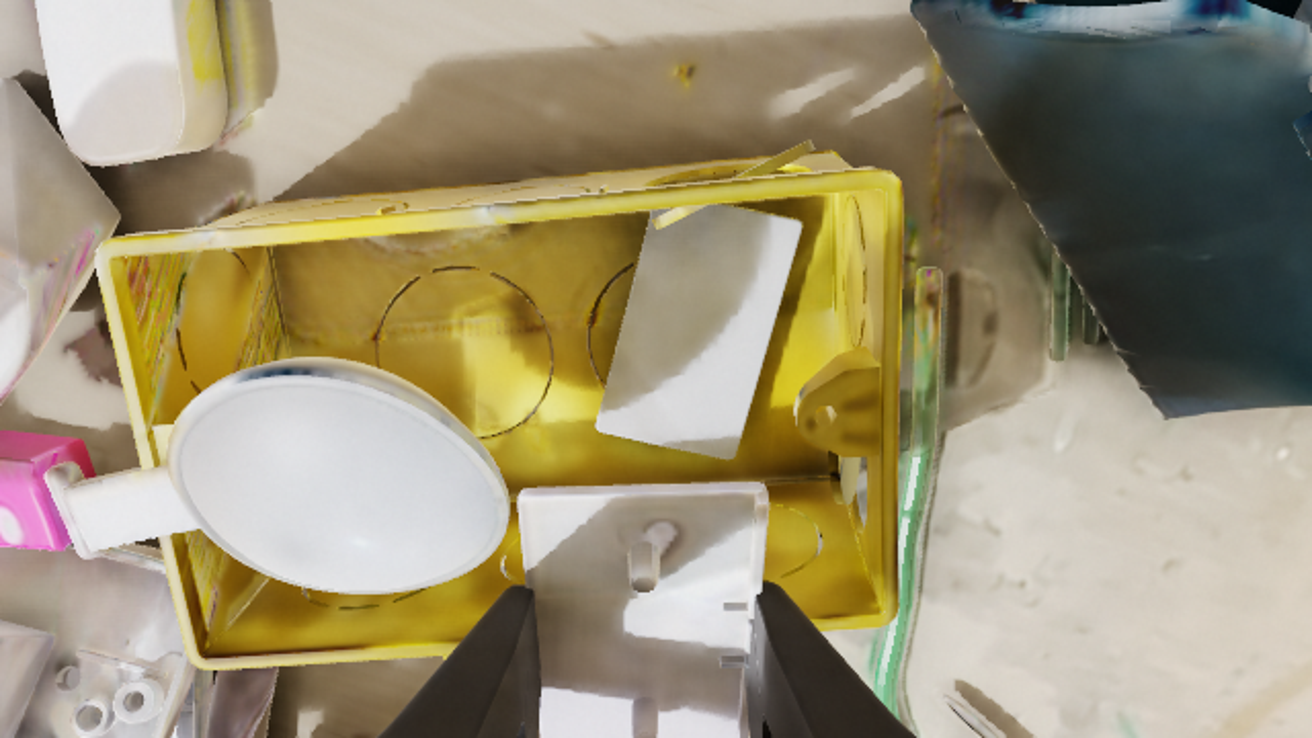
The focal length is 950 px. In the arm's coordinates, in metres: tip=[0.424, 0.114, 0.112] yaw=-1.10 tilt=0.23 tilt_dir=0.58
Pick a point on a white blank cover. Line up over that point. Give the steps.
White blank cover: pixel (710, 357)
Spot straight below the gripper: (651, 433)
Offset right in the image ≈ 0.010 m
Offset up in the image ≈ 0.016 m
Image right, in the arm's axes = (cos(yaw), sin(yaw)) = (cos(-1.10), sin(-1.10)) = (0.454, -0.891)
Image up, in the arm's axes = (-sin(yaw), cos(yaw)) = (0.891, 0.454)
Move = offset right × image right + offset up × image up = 0.010 × (0.454, -0.891) + 0.016 × (0.891, 0.454) = (0.019, -0.002) m
Goal = tip + move = (0.424, 0.114) + (0.019, -0.002) = (0.443, 0.112) m
Length of the move = √(0.019² + (-0.002)²) = 0.019 m
Lined up already (within 0.02 m)? 0.019 < 0.02, so yes
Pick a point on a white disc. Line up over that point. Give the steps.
White disc: pixel (345, 488)
Spot straight below the gripper: (651, 433)
Offset right in the image ≈ -0.036 m
Offset up in the image ≈ 0.014 m (measured in the arm's xy plane; from this camera angle, the point appears below the landing spot)
Image right, in the arm's axes = (cos(yaw), sin(yaw)) = (cos(-1.10), sin(-1.10)) = (0.454, -0.891)
Image up, in the arm's axes = (-sin(yaw), cos(yaw)) = (0.891, 0.454)
Move = offset right × image right + offset up × image up = -0.036 × (0.454, -0.891) + 0.014 × (0.891, 0.454) = (-0.004, 0.038) m
Goal = tip + move = (0.424, 0.114) + (-0.004, 0.038) = (0.420, 0.152) m
Length of the move = √((-0.004)² + 0.038²) = 0.038 m
Lined up already (within 0.02 m)? 0.038 ≥ 0.02, so no
